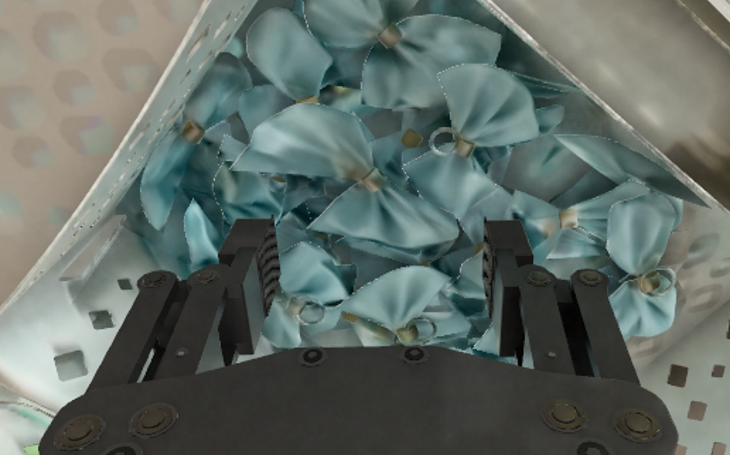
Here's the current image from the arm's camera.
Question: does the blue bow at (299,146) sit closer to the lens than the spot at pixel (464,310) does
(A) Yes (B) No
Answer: (A) Yes

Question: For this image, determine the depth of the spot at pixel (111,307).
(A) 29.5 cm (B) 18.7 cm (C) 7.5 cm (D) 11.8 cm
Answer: (B) 18.7 cm

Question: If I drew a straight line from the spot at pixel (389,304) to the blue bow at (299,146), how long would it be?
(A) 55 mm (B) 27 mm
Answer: (A) 55 mm

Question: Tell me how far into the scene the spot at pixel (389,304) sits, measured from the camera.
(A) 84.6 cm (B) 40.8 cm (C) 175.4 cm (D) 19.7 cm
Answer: (D) 19.7 cm

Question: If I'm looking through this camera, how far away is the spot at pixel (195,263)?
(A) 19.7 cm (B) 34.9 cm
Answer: (A) 19.7 cm

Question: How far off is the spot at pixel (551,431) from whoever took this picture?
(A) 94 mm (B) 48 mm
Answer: (A) 94 mm

